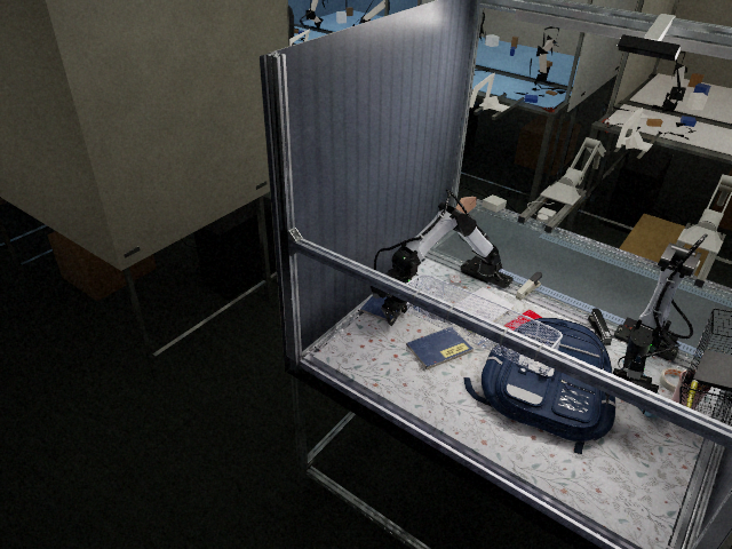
How far is pixel (670, 366) to the dark blue book at (453, 344)? In metres, please. Tell me briefly. Looks like 0.71 m.
How far into the scene is the dark blue book at (453, 344), counting from the camera? In metres, please. Tell me briefly. Close to 1.94 m.
Measure how much further back pixel (243, 279) is relative to pixel (195, 479). In metres, please. Answer in a sentence. It's 0.95 m deeper.
Estimate depth: the black stapler at (598, 327). In metres, please. Tell me briefly. About 2.01 m from the camera.
Estimate depth: pixel (410, 22). In metres, please. Answer in a sentence. It's 1.76 m away.
At what distance from the camera does pixel (8, 408) appear? In metres, please. Tell me briefly. Somewhere near 2.65 m.
Of pixel (670, 366) and pixel (42, 352), which sits deeper in the scene? Answer in a sentence. Pixel (42, 352) is more distant.
